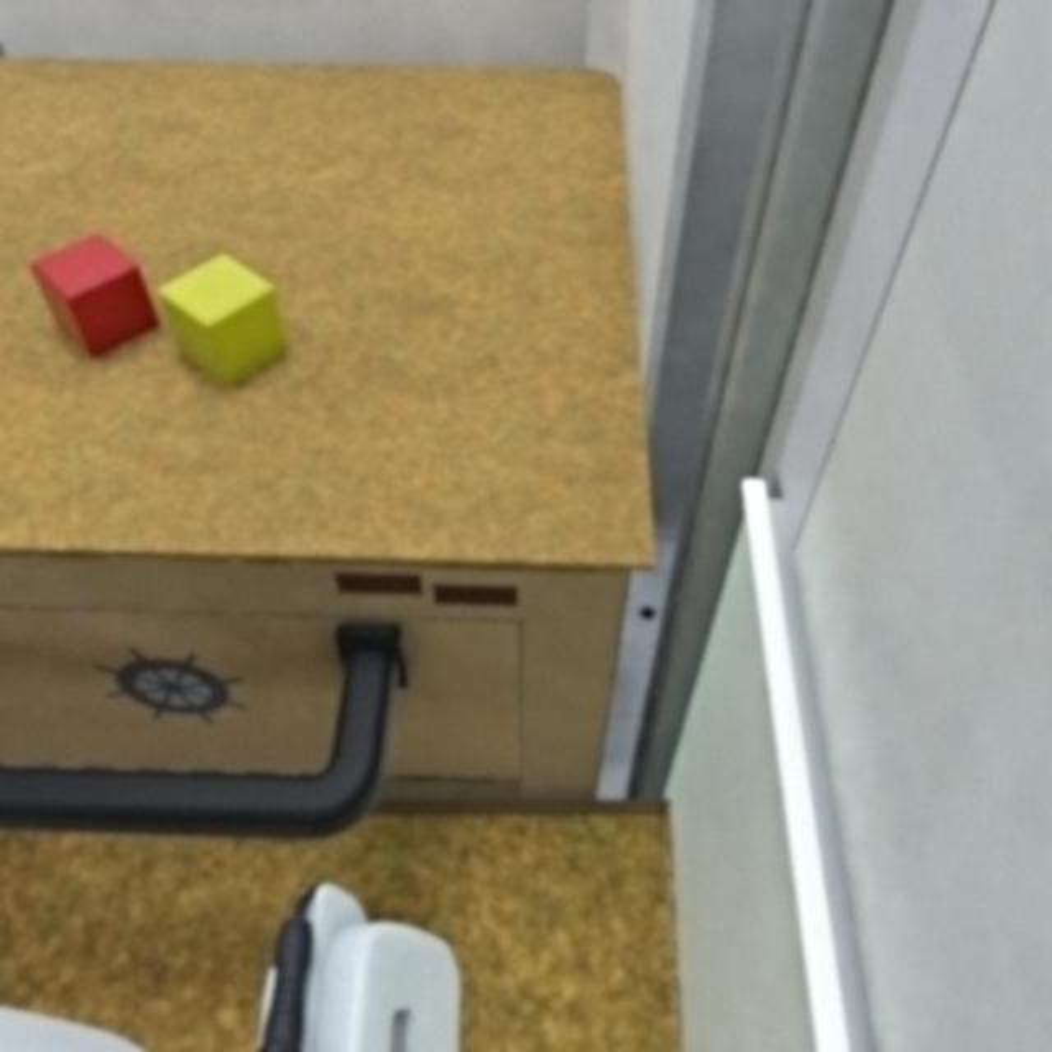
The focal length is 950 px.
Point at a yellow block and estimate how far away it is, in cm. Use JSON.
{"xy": [221, 336], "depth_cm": 40.0}
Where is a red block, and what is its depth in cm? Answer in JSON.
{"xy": [97, 278], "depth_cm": 41.1}
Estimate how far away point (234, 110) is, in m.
0.577
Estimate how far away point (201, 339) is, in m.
0.404
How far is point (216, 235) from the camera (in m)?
0.494
